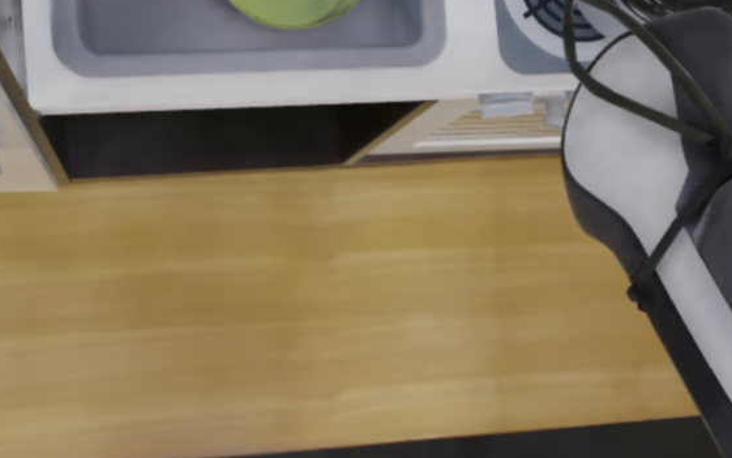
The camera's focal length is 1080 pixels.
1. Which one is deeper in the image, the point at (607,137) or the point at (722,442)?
The point at (607,137)
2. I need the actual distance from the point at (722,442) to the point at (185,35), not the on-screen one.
540 millimeters
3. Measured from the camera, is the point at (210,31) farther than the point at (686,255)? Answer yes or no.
Yes
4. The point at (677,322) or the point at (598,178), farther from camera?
The point at (598,178)
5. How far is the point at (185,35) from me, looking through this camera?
766 millimeters
